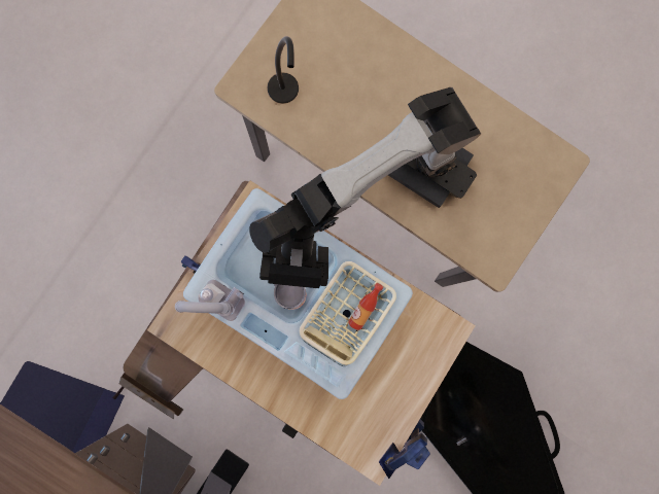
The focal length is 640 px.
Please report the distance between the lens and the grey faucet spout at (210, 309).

The estimated depth of the grey faucet spout at (210, 309) from the camera is 114cm.

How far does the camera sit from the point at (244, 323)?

From the look of it, the point at (244, 323) is 133cm from the camera.

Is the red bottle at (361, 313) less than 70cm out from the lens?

nope

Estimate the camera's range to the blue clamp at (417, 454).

In camera coordinates, the blue clamp at (417, 454) has a depth of 129cm.

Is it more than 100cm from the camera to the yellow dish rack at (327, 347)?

yep

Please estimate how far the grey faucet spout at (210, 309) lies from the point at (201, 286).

distance from the grey faucet spout at (210, 309) to the point at (201, 286) is roughly 17cm

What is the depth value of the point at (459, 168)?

From where the picture was taken, the point at (459, 168) is about 141cm away.

